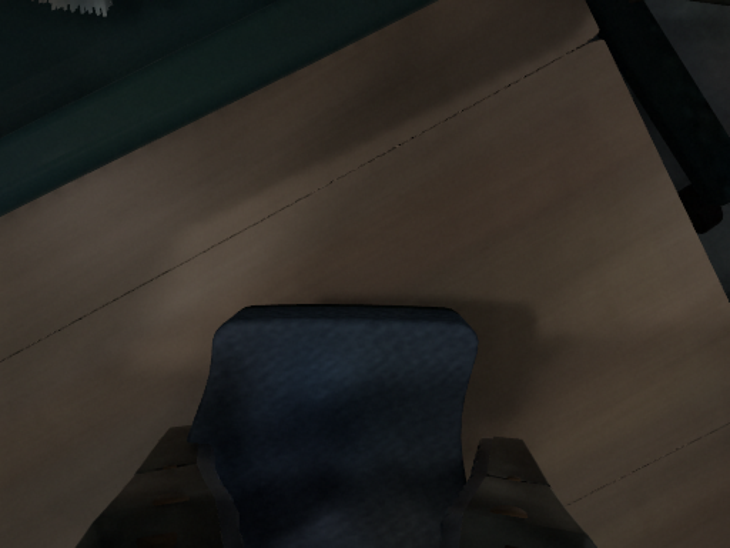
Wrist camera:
Camera-wise, point column 509, row 230 or point column 445, row 386, which is closer?
The nearer one is point column 445, row 386.
Is point column 581, row 32 less than 0.098 m from the camera?
no
Depth to point column 327, row 86, please.
That's 0.221 m.
Estimate the camera's range to point column 546, row 540.
It's about 0.111 m away.
From the camera, how far is point column 294, row 94?
Estimated at 0.221 m.
Estimate depth: point column 310, row 341.
Somewhere near 0.161 m.
Calculate the distance from point column 509, row 230 to point column 445, row 386.
Estimated: 0.083 m.
